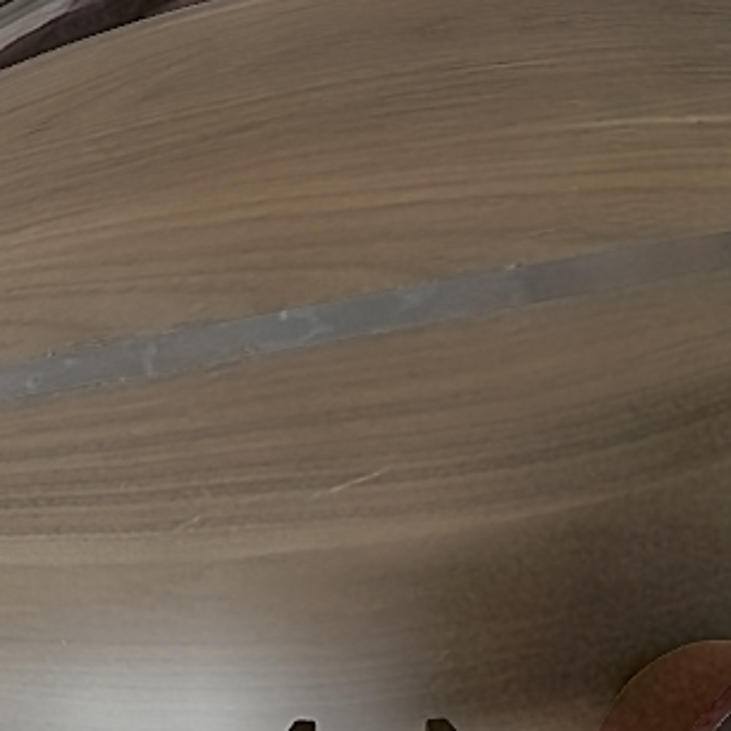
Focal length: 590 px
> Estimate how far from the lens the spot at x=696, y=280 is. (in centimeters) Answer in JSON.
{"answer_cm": 23}
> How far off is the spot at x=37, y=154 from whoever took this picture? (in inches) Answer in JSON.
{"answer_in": 12}
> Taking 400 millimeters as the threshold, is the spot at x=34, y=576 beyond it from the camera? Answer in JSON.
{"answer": false}
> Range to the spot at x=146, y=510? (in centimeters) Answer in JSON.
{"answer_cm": 22}
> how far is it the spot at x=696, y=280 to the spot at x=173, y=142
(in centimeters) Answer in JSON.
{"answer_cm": 27}
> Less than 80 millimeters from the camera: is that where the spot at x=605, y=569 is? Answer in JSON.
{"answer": false}
